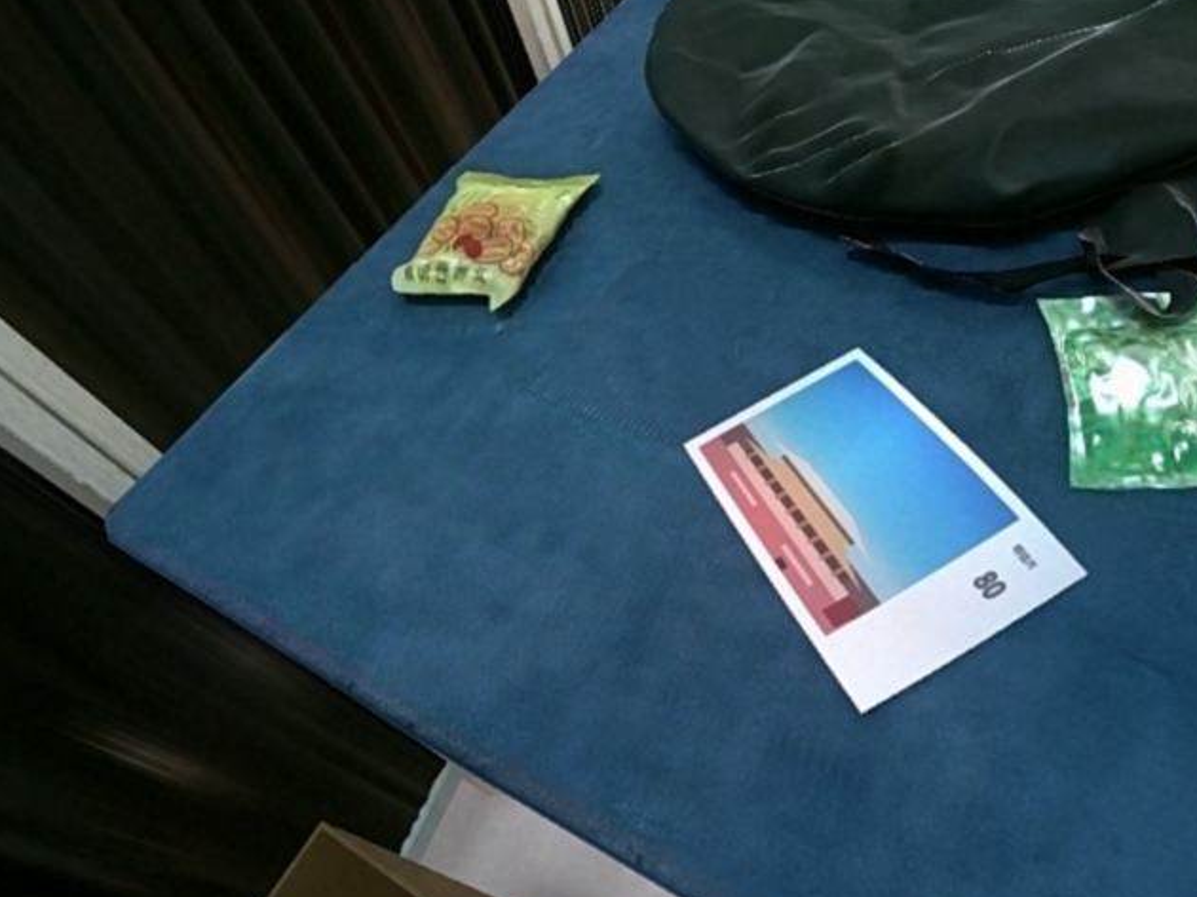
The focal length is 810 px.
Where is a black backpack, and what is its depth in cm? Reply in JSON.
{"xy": [1074, 59], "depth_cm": 37.5}
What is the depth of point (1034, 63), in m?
0.393
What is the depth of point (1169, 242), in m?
0.351
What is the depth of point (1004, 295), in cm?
36.9
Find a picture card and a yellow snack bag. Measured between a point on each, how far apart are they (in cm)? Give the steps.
Picture card: pixel (901, 584), depth ≈ 29.2 cm
Yellow snack bag: pixel (498, 225), depth ≈ 45.6 cm
Difference in the image plane ≈ 25.1 cm
Depth difference = 45.6 − 29.2 = 16.4 cm
Distance = √(difference in the image plane² + depth difference²) = √(25.1² + 16.4²) = 30.0 cm
